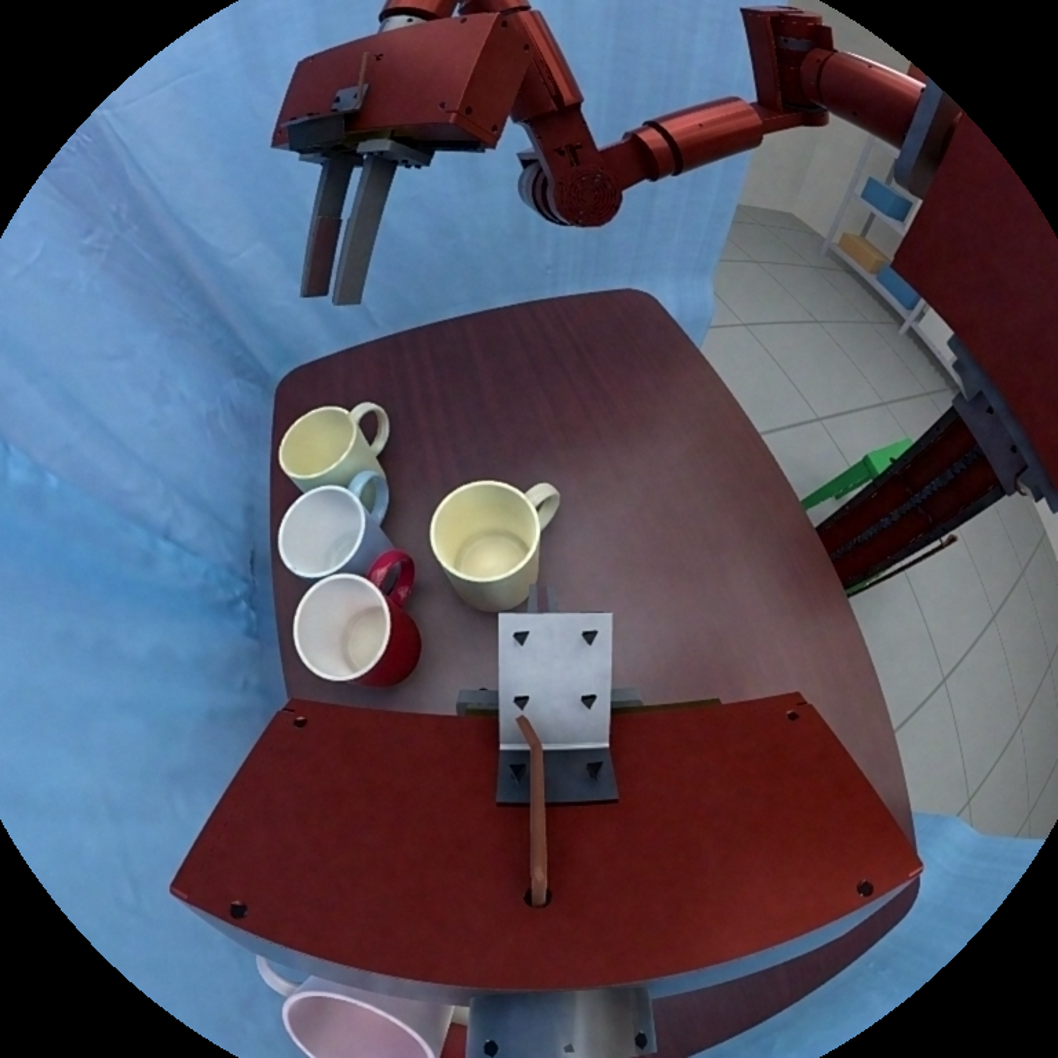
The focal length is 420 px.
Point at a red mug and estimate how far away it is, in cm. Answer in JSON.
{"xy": [382, 650], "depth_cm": 26.7}
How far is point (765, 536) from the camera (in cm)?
40.5
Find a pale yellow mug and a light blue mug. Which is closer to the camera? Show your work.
Pale yellow mug: pixel (493, 547), depth ≈ 39.3 cm
Light blue mug: pixel (307, 542), depth ≈ 34.5 cm
Comparison: 34.5 < 39.3
Answer: light blue mug
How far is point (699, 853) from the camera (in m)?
0.062
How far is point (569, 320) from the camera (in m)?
0.544
